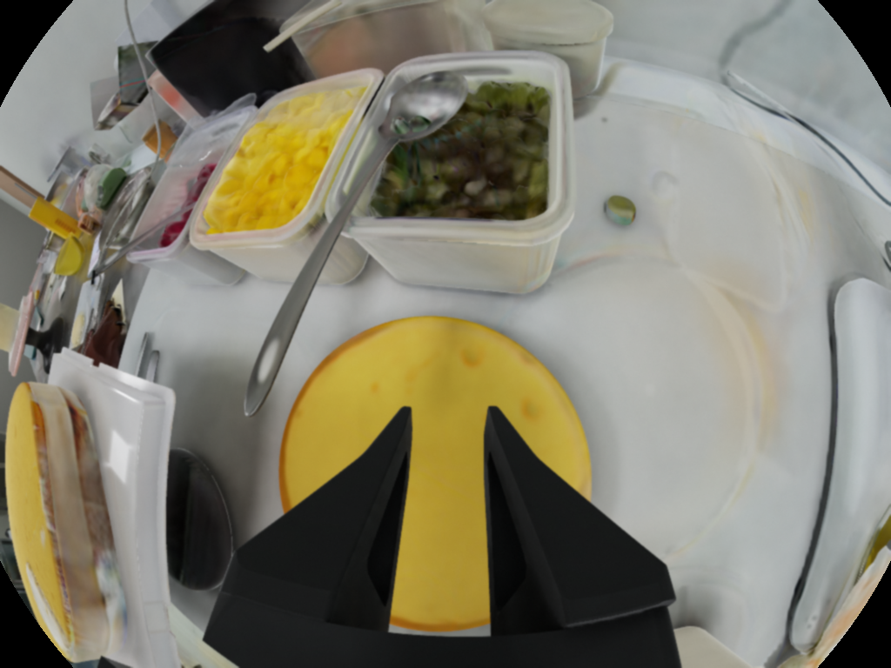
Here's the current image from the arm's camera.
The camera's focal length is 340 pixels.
Q: What would it take, sideways and vertically, for the arm to point at the green fruit tub at (520,252)?
(1) right 4.0 centimeters and down 2.2 centimeters
(2) left 4.0 centimeters and down 2.2 centimeters
(3) left 4.0 centimeters and up 2.2 centimeters
(4) right 4.0 centimeters and up 2.2 centimeters
A: (4)
Q: Say the move that gets the fingers lined up with the white cake stand at (128,411).
(1) left 19.4 centimeters and up 3.1 centimeters
(2) left 19.4 centimeters and down 3.1 centimeters
(3) right 19.4 centimeters and up 3.1 centimeters
(4) right 19.4 centimeters and down 3.1 centimeters
A: (2)
Q: how much do we translate the arm in the plane at right angles to the fingers to target point (231,541)
(1) right 21.8 centimeters and up 23.0 centimeters
(2) left 21.8 centimeters and up 23.0 centimeters
(3) left 21.8 centimeters and down 23.0 centimeters
(4) right 21.8 centimeters and down 23.0 centimeters
A: (3)
Q: Can you tell me the distance from the gripper's fingers to the steel serving spoon at (448,90)?
(1) 53.8 centimeters
(2) 27.2 centimeters
A: (2)
Q: to point at the red fruit tub at (198,150) how must the gripper move in left right and up down
(1) right 29.1 centimeters and down 11.5 centimeters
(2) left 29.1 centimeters and up 11.5 centimeters
(3) right 29.1 centimeters and up 11.5 centimeters
(4) left 29.1 centimeters and down 11.5 centimeters
A: (2)
Q: Would you say the end effector should go up or down, in its camera view, to point directly at point (570,117)?
(1) down
(2) up
A: (2)
